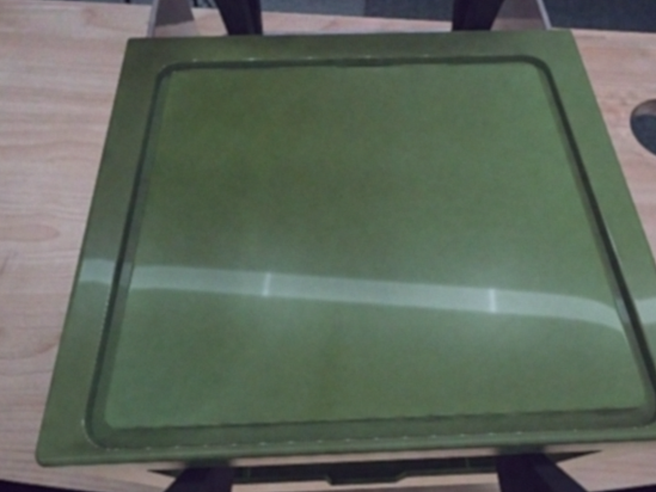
Say how much deeper the point at x=633, y=17 sits than the point at x=357, y=334.
~109.4 cm.

Quick check: how far is the point at x=547, y=259 from the green storage box at x=387, y=195?
~4.2 cm.

Say how far the point at x=357, y=334 is from the point at x=633, y=17.
~144.2 cm.

How much distance separates the camera from the green storage box at x=387, y=195?
~13.0 cm.

